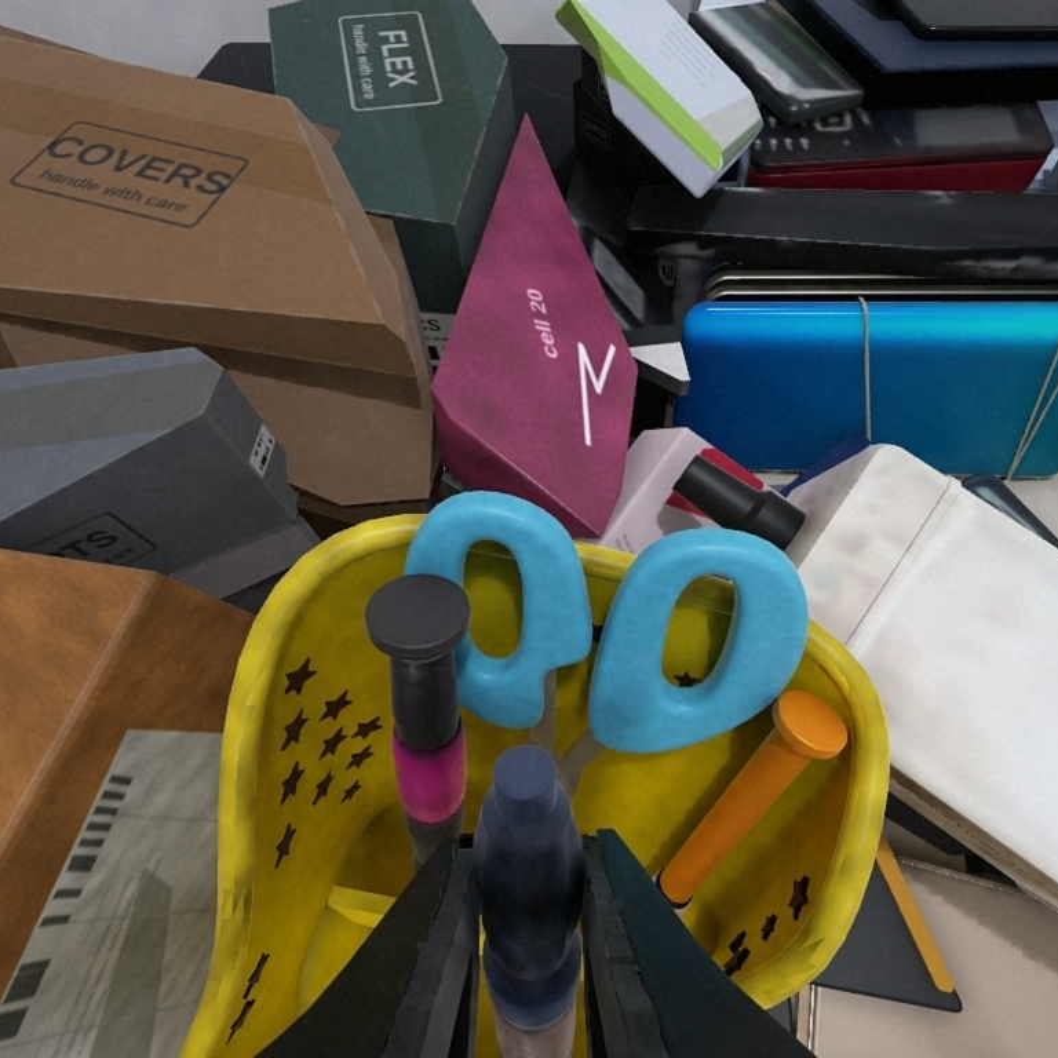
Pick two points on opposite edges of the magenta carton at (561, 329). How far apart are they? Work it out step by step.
Actual span ≈ 6.4 cm
Opposite edges: (462, 295), (632, 354)
Span in the image = √((632 - 462)² + (354 - 295)²) = 180 px
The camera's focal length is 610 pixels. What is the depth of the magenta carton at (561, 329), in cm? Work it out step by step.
Distance = focal length · actual span / span in the image = 610 · 6.4 / 180 = 21.7 cm
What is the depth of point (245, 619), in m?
0.162
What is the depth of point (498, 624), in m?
0.131
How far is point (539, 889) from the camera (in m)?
0.071
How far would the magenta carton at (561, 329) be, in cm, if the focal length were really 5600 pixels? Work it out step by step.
Distance = focal length · actual span / span in the image = 5600 · 6.4 / 180 = 199.1 cm
